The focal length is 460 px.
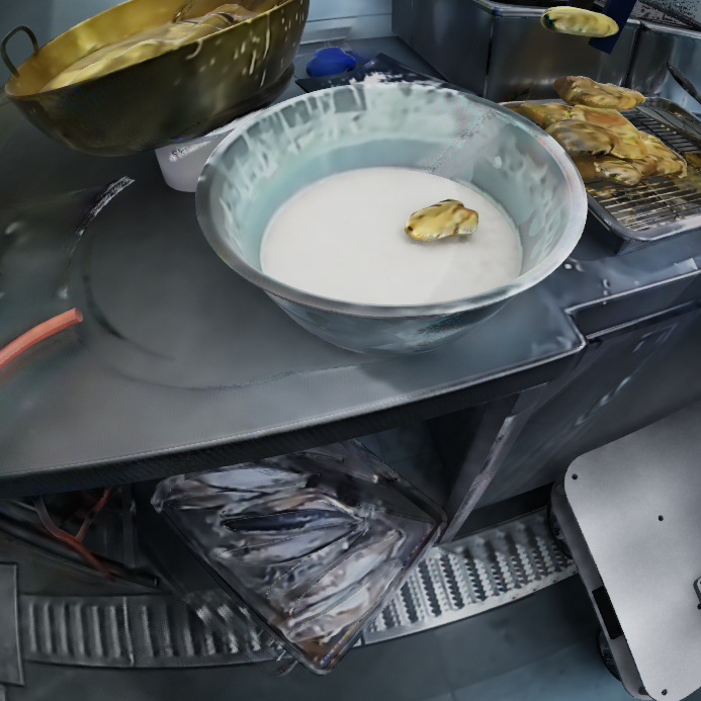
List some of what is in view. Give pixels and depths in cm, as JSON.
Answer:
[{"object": "yellow food", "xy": [598, 24], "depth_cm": 28.3}, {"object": "brass wok", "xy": [183, 82], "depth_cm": 33.2}]

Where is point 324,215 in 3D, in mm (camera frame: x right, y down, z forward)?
(-25, -125, 415)

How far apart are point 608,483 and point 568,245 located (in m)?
0.710

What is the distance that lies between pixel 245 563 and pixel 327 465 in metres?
0.278

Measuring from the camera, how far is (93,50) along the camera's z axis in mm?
490

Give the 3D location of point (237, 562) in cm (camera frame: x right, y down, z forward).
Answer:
(-23.5, 43.9, 86.3)

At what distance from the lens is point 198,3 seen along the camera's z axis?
51.9cm

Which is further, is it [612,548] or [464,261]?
[612,548]

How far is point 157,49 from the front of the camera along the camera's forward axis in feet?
1.383

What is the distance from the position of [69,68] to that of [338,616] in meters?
1.017

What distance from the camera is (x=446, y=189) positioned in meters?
0.429

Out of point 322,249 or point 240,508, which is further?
point 240,508

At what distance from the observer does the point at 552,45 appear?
0.485 meters

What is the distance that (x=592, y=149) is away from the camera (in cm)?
38.7

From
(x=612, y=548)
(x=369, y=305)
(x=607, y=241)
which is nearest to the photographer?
(x=369, y=305)

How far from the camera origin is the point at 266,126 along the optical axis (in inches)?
14.93

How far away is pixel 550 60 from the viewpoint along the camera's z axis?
50.5cm

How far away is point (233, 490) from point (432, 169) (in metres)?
0.792
